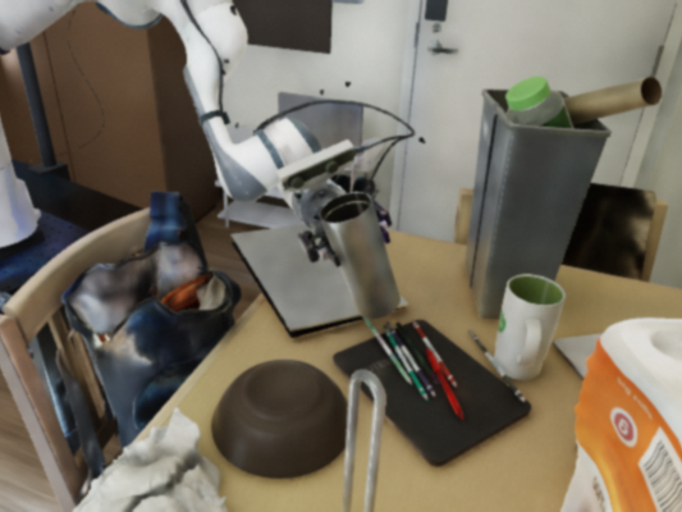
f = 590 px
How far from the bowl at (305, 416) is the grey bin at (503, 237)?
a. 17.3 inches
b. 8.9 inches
a. 17.3 inches
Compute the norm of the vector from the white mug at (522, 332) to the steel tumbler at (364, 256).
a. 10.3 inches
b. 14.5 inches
a. 10.3 inches
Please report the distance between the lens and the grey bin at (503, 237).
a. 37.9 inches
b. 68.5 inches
a. 37.9 inches
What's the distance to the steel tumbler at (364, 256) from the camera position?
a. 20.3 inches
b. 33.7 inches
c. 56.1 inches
b. 33.7 inches
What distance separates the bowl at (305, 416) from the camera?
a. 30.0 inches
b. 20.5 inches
a. 30.0 inches
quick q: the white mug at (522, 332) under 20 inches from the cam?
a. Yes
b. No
b. No
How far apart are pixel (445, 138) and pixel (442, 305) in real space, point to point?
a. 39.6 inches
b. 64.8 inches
b. 64.8 inches
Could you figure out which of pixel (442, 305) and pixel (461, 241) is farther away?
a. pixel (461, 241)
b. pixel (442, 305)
a. pixel (461, 241)
